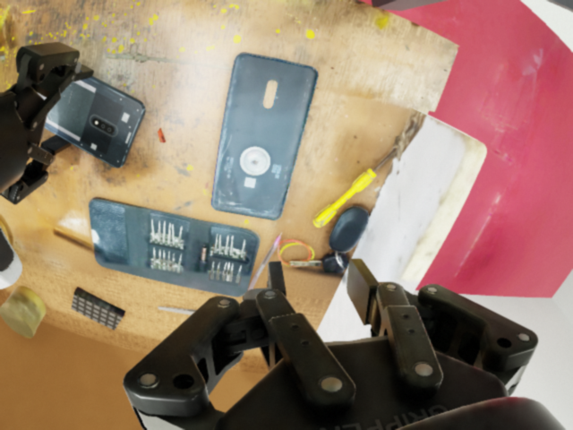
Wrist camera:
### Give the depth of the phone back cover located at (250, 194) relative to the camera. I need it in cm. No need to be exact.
32

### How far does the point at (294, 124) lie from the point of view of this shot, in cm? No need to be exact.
28

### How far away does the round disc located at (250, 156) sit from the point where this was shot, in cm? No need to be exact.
29

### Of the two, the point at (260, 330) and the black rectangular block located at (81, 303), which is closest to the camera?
point at (260, 330)

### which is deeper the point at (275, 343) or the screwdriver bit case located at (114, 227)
screwdriver bit case located at (114, 227)

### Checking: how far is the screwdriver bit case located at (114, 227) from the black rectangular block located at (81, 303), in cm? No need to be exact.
18

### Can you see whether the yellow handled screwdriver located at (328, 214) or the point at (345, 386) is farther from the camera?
yellow handled screwdriver located at (328, 214)

